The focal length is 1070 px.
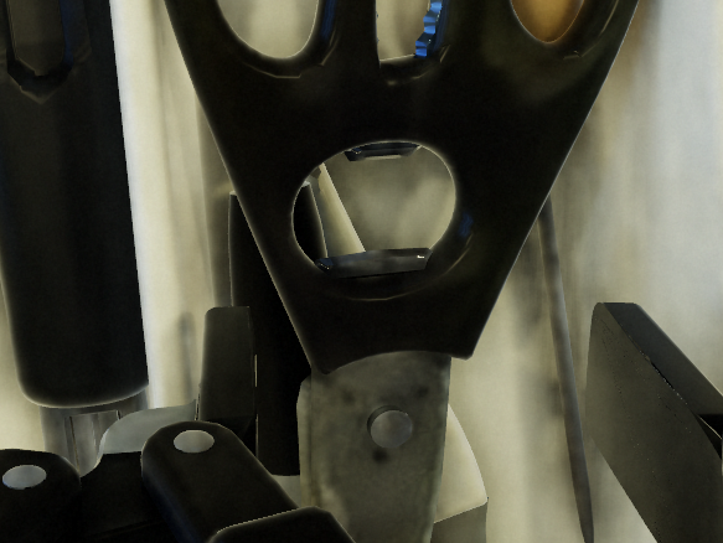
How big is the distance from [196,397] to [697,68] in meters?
0.098

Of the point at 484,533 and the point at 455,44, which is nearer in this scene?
the point at 455,44

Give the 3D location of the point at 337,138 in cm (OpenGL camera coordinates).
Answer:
(-0.4, 2.2, -17.3)

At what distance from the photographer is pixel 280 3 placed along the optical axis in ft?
0.672

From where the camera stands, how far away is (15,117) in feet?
0.602

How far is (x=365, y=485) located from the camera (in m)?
0.197

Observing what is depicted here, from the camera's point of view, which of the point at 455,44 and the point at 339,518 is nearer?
the point at 455,44

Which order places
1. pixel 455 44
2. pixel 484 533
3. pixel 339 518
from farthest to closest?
pixel 484 533, pixel 339 518, pixel 455 44

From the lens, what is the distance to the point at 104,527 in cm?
11.6

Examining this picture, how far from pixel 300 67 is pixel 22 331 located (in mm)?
72

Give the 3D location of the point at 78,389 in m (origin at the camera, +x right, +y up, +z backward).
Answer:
(-0.052, -0.022, -0.195)

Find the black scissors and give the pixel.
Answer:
(385,377)

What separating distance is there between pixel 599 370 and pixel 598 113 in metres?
0.063

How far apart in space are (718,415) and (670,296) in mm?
63

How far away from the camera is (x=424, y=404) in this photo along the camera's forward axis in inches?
7.68

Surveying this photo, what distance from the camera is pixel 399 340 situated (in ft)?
0.618

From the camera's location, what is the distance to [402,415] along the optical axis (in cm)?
19.2

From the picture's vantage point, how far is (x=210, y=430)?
125 mm
